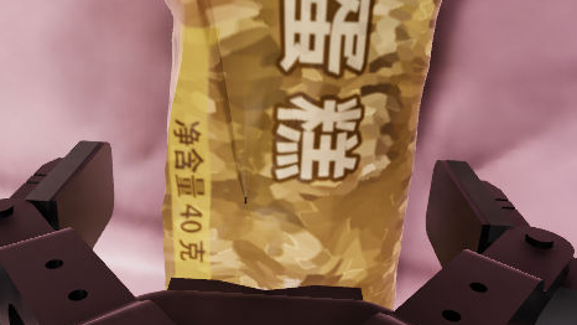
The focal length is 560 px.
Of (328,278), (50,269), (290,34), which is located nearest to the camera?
(50,269)

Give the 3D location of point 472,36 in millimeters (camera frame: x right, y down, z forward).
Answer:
(49, -34, 151)

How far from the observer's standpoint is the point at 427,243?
17.6 centimetres

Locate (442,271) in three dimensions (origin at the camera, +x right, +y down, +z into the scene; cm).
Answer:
(2.3, 1.6, 8.6)

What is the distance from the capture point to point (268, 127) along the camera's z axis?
0.131 m

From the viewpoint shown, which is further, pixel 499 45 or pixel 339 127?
pixel 499 45

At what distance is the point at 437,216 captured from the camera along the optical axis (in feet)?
0.473

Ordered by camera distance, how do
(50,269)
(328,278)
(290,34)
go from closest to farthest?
(50,269) < (290,34) < (328,278)

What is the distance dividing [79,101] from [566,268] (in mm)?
127

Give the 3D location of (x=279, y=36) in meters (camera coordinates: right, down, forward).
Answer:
(-0.002, -0.028, 0.125)

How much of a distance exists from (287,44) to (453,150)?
6.7 centimetres

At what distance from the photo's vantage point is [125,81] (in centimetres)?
15.6

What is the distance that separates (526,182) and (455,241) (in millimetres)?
52

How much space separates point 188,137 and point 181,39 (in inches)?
0.88

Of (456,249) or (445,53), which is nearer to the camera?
(456,249)

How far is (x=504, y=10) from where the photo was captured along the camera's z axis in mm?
149

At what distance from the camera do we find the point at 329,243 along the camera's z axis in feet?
0.466

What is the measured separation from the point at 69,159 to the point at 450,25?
102 millimetres

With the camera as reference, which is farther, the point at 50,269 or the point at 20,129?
the point at 20,129

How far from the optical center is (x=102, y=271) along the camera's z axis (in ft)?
0.264

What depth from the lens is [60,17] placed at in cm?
14.9

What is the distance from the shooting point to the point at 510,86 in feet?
0.514

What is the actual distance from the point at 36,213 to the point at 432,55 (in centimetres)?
10.6
